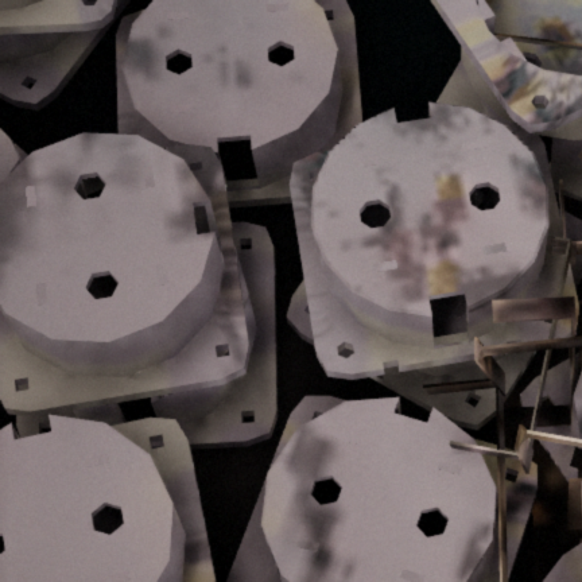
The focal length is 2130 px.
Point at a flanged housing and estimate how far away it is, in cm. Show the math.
Location: (62, 332)
Opposite edges: (89, 133), (129, 400)
Apparent span = sqrt((129 - 89)^2 + (400 - 133)^2) = 270 px
Physical span: about 4.7 cm
Depth = focal length * physical span / apparent span = 2130 * 4.7 / 270 = 37.1 cm
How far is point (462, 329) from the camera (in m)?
0.377
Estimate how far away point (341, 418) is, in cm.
37.0
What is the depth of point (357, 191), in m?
0.368
